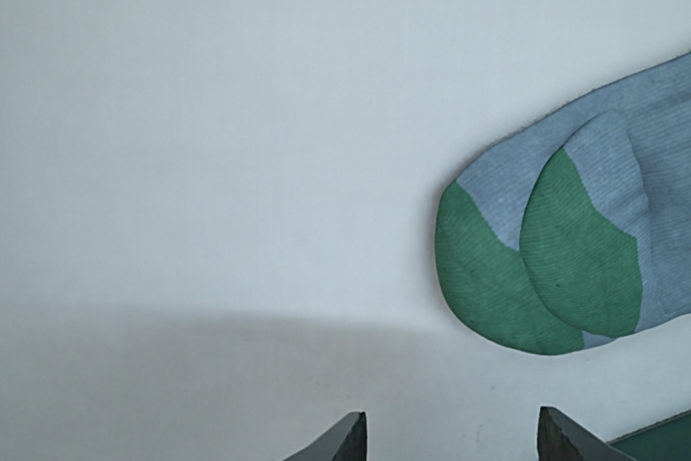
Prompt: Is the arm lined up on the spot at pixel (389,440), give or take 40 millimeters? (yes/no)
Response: no

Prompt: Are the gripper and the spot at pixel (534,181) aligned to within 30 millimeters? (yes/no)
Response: no

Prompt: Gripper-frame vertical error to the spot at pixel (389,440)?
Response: down: 78 millimeters

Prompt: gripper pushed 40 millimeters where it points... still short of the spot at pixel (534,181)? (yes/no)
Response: yes

